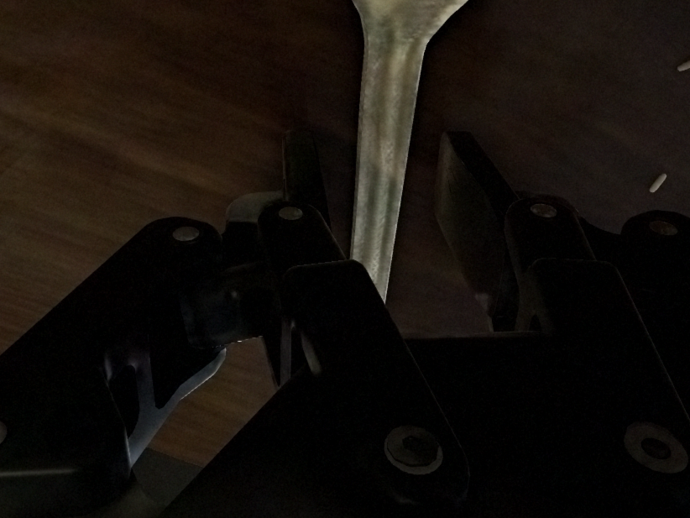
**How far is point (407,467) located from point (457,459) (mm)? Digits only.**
6

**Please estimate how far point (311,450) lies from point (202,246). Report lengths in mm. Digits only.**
44

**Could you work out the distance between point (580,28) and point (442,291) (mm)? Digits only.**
80

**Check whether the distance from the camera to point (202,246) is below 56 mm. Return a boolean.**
False

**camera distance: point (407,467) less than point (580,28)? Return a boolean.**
True

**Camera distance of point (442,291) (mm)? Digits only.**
210

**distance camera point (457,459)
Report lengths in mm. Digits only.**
77

